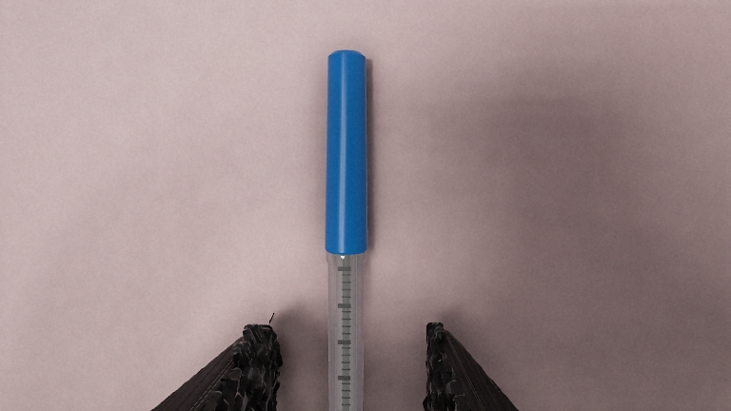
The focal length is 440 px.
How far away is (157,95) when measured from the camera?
9.6 centimetres

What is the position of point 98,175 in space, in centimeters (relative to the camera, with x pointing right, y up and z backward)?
(-5.9, 0.7, -9.8)

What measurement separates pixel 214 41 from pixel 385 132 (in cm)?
4.1

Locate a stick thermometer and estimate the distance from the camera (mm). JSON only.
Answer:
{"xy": [354, 223], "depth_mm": 90}

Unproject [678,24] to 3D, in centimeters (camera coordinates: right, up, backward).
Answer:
(6.4, 3.7, -9.1)

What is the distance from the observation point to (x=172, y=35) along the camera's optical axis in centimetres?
9.5

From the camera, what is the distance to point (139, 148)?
97 millimetres

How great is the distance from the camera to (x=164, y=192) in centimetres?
9.8

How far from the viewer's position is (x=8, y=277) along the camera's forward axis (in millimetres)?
101

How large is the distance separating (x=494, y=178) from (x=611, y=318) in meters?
0.041

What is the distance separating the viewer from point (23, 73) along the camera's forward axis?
96mm

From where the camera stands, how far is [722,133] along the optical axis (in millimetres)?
93

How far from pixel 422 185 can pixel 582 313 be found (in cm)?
4.6

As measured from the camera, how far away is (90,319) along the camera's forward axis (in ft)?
0.333

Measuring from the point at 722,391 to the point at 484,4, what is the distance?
101 millimetres
